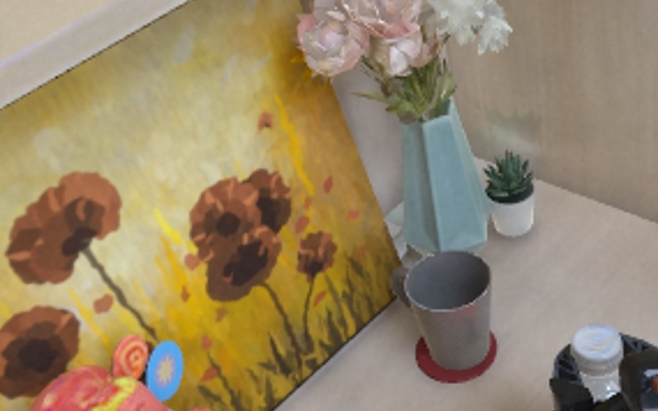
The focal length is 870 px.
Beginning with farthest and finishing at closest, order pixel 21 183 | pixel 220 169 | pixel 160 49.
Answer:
pixel 220 169 > pixel 160 49 > pixel 21 183

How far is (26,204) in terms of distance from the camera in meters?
0.72

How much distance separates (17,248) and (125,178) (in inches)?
4.11

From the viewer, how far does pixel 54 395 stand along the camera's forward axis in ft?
2.27

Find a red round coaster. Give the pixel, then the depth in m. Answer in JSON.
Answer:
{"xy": [455, 377], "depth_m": 0.888}

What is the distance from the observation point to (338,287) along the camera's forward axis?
939 mm

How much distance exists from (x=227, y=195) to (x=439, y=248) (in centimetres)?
26.6

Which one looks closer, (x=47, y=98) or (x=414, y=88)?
(x=47, y=98)

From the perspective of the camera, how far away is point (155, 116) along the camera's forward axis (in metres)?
0.77

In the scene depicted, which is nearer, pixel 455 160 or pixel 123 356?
pixel 123 356

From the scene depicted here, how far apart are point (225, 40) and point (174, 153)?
0.11m

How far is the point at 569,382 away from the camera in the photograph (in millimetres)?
623

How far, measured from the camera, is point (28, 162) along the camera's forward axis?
71.4 cm

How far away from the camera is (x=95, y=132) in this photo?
743 millimetres

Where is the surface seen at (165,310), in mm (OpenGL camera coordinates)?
(-148, -97, -811)

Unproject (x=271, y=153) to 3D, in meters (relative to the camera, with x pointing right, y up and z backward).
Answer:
(-0.054, 0.049, -0.855)

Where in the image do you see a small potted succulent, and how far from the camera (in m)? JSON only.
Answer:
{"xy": [513, 199], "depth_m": 1.003}

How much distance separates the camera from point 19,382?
737 millimetres

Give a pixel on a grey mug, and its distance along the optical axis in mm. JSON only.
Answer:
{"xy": [439, 278], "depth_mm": 904}

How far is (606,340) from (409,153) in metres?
0.35
